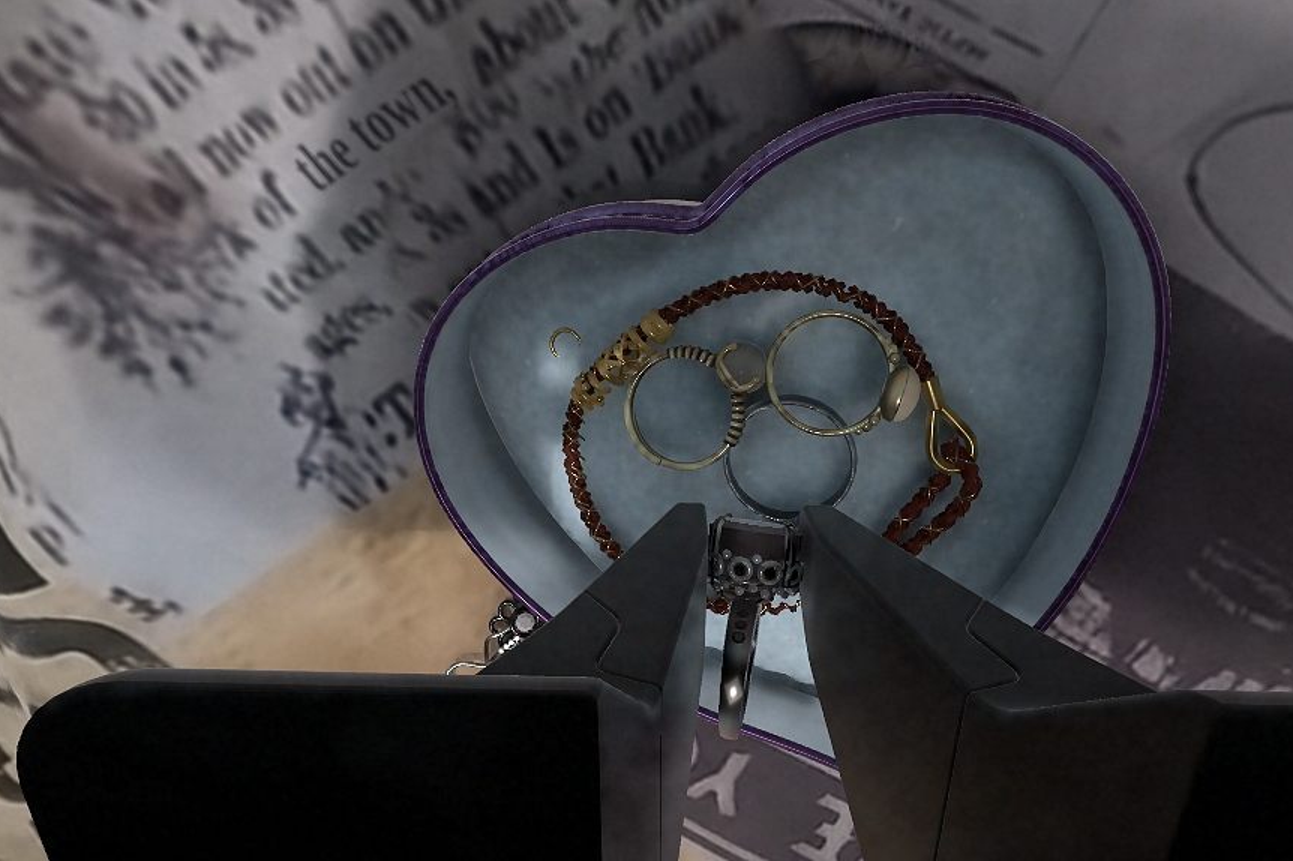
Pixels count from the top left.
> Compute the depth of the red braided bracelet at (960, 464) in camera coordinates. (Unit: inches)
4.6 inches
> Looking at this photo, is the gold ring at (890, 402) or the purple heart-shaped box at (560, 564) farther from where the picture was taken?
The purple heart-shaped box
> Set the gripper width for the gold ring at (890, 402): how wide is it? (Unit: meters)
0.020 meters
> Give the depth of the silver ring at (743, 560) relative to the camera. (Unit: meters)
0.101 meters
